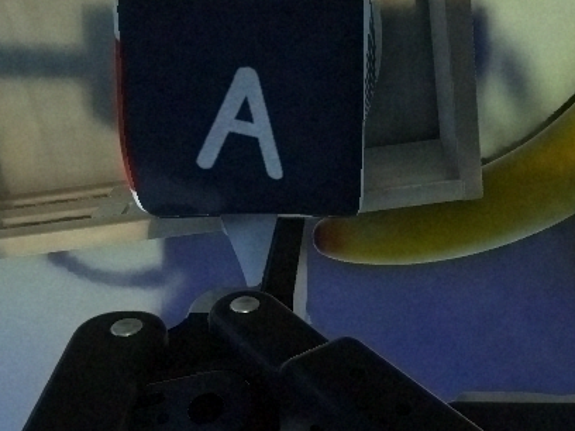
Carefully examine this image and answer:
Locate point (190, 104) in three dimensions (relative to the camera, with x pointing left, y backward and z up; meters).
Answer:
(0.029, -0.210, 0.034)

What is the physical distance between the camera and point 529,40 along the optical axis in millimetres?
276

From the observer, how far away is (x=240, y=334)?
108 millimetres

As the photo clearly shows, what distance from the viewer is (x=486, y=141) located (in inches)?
11.66

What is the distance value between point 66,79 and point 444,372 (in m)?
0.23

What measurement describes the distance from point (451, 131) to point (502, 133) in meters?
0.06

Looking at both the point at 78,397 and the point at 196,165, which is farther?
the point at 196,165

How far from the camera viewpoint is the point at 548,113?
0.29 m

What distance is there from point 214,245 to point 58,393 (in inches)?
9.07

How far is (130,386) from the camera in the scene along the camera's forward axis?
3.92 inches

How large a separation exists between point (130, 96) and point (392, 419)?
0.15m

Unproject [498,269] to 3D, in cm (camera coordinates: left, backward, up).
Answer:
(-10.3, -32.4, -2.6)

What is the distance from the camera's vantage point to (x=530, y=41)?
276 mm

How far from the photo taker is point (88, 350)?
4.18 inches

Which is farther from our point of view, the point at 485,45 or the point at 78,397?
the point at 485,45

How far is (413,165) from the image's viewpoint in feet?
0.88

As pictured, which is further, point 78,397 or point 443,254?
point 443,254

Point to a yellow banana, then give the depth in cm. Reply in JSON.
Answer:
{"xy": [561, 179], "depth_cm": 26.4}
